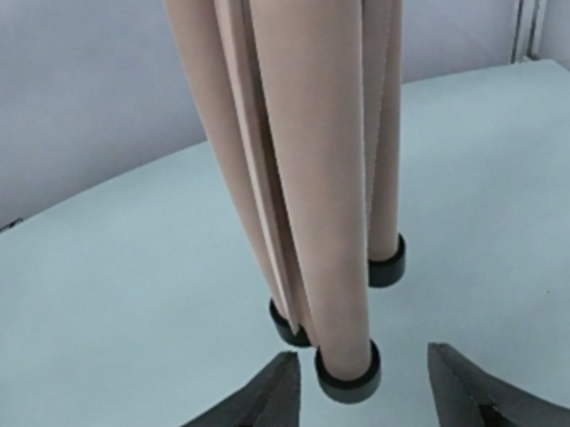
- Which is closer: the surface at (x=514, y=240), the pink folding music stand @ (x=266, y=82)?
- The pink folding music stand @ (x=266, y=82).
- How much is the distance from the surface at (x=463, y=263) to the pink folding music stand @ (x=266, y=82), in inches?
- 9.1 inches.
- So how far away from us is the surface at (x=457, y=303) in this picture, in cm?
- 23.1 centimetres.
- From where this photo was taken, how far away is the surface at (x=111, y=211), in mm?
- 367 millimetres.
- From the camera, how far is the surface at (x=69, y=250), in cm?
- 34.8 centimetres.
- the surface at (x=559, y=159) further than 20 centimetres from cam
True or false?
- True.
